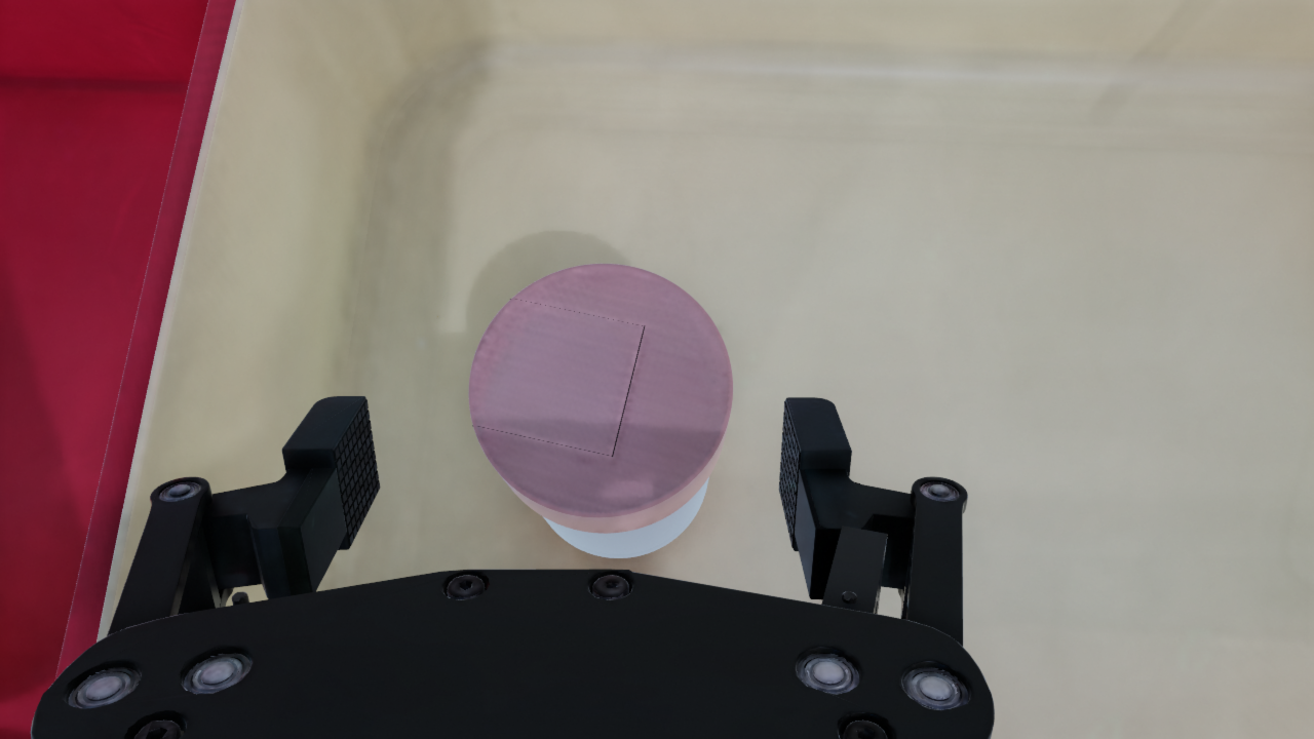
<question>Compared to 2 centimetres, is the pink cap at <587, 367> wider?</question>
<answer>Yes.</answer>
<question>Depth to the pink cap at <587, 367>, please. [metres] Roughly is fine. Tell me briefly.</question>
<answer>The z-distance from the camera to the pink cap at <587, 367> is 0.17 metres.</answer>
